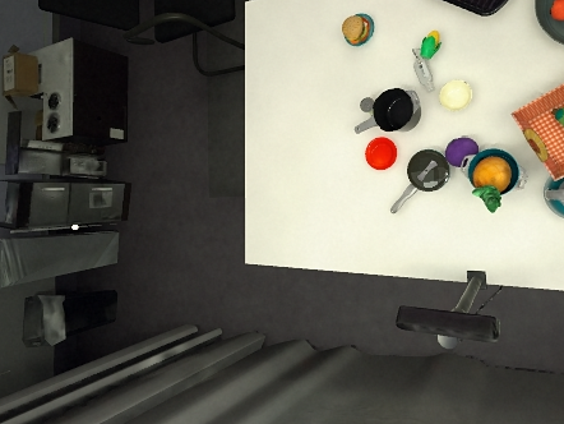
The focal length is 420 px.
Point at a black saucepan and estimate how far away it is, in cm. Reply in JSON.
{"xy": [400, 115], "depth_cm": 117.7}
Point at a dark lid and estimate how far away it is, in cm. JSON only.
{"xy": [420, 173], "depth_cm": 110.8}
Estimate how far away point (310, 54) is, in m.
1.34
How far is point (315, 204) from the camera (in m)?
1.29
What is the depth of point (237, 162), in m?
2.40
